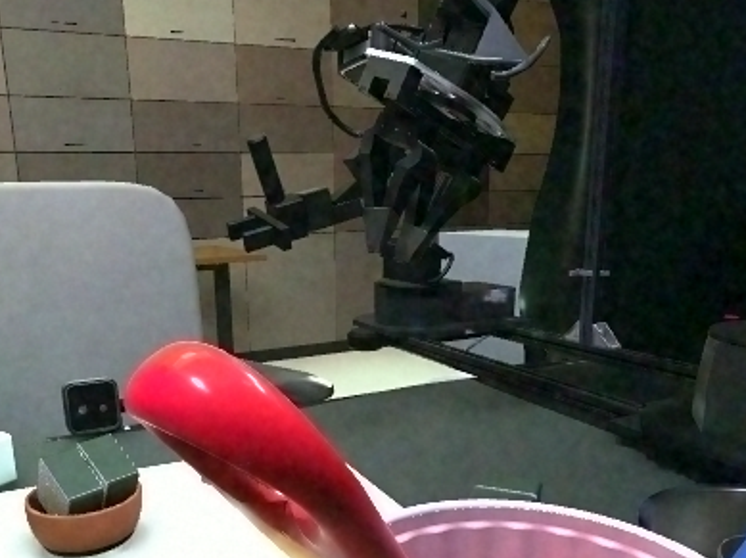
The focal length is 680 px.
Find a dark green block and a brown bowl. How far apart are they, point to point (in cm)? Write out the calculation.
Dark green block: at (119, 489), depth ≈ 39.0 cm
Brown bowl: at (81, 528), depth ≈ 37.1 cm
Offset in the image plane ≈ 2.4 cm
Depth offset = 39.0 − 37.1 = 1.9 cm
Distance = √(offset in the image plane² + depth offset²) = √(2.4² + 1.9²) = 3.1 cm
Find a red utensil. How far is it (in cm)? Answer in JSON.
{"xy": [328, 503], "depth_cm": 5.3}
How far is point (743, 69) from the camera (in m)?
0.65
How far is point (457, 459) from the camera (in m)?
0.53
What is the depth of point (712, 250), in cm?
69.5
